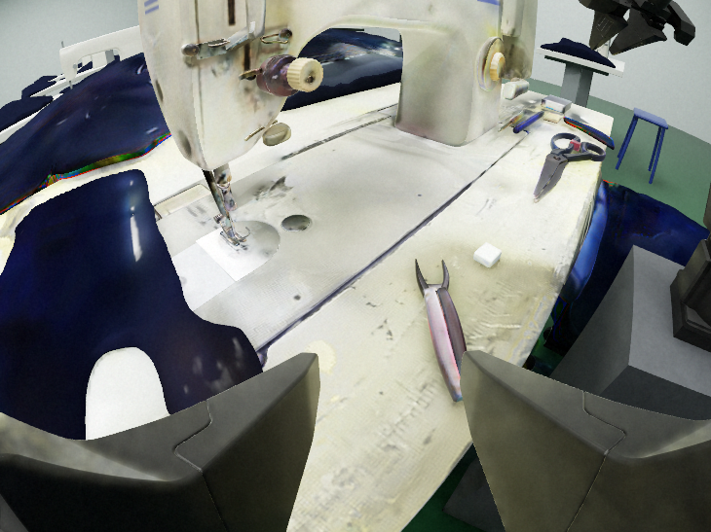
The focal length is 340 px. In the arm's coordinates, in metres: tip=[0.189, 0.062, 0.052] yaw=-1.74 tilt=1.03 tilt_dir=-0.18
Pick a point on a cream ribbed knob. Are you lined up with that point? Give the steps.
Cream ribbed knob: pixel (299, 71)
Where the gripper would land, going straight down: (381, 458)
Offset right in the picture ≈ -0.041 m
Offset up in the picture ≈ 0.131 m
Picture right, in the arm's axes = (cos(yaw), sin(yaw)) = (cos(-1.74), sin(-1.74)) = (-0.168, -0.986)
Picture up, in the arm's axes = (-sin(yaw), cos(yaw)) = (0.986, -0.168)
Move = offset right * picture right + offset up * picture up = -0.041 * (-0.168, -0.986) + 0.131 * (0.986, -0.168) = (0.136, 0.018) m
Goal = tip + move = (0.189, 0.062) + (0.136, 0.018) = (0.325, 0.080) m
Length of the move = sqrt(0.136^2 + 0.018^2) = 0.137 m
Lined up (within 0.02 m)? 0.137 >= 0.02, so no
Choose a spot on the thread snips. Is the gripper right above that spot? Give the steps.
Thread snips: pixel (447, 352)
Where the gripper would land, going straight down: (381, 458)
Offset right in the picture ≈ 0.035 m
Offset up in the picture ≈ 0.053 m
Picture right, in the arm's axes = (cos(yaw), sin(yaw)) = (cos(-1.74), sin(-1.74)) = (-0.168, -0.986)
Picture up, in the arm's axes = (-sin(yaw), cos(yaw)) = (0.986, -0.168)
Move = offset right * picture right + offset up * picture up = 0.035 * (-0.168, -0.986) + 0.053 * (0.986, -0.168) = (0.046, -0.043) m
Goal = tip + move = (0.189, 0.062) + (0.046, -0.043) = (0.235, 0.019) m
Length of the move = sqrt(0.046^2 + (-0.043)^2) = 0.063 m
Lined up (within 0.02 m)? 0.063 >= 0.02, so no
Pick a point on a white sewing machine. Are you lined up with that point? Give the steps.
White sewing machine: pixel (202, 43)
Where the gripper would land, going straight down: (381, 458)
Offset right in the picture ≈ -0.085 m
Offset up in the picture ≈ 0.116 m
Picture right, in the arm's axes = (cos(yaw), sin(yaw)) = (cos(-1.74), sin(-1.74)) = (-0.168, -0.986)
Picture up, in the arm's axes = (-sin(yaw), cos(yaw)) = (0.986, -0.168)
Move = offset right * picture right + offset up * picture up = -0.085 * (-0.168, -0.986) + 0.116 * (0.986, -0.168) = (0.129, 0.064) m
Goal = tip + move = (0.189, 0.062) + (0.129, 0.064) = (0.318, 0.126) m
Length of the move = sqrt(0.129^2 + 0.064^2) = 0.144 m
Lined up (within 0.02 m)? 0.144 >= 0.02, so no
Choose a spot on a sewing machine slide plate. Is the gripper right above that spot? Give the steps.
Sewing machine slide plate: pixel (211, 276)
Where the gripper would land, going straight down: (381, 458)
Offset right in the picture ≈ -0.116 m
Offset up in the picture ≈ 0.114 m
Picture right, in the arm's axes = (cos(yaw), sin(yaw)) = (cos(-1.74), sin(-1.74)) = (-0.168, -0.986)
Picture up, in the arm's axes = (-sin(yaw), cos(yaw)) = (0.986, -0.168)
Move = offset right * picture right + offset up * picture up = -0.116 * (-0.168, -0.986) + 0.114 * (0.986, -0.168) = (0.132, 0.095) m
Goal = tip + move = (0.189, 0.062) + (0.132, 0.095) = (0.321, 0.157) m
Length of the move = sqrt(0.132^2 + 0.095^2) = 0.163 m
Lined up (within 0.02 m)? 0.163 >= 0.02, so no
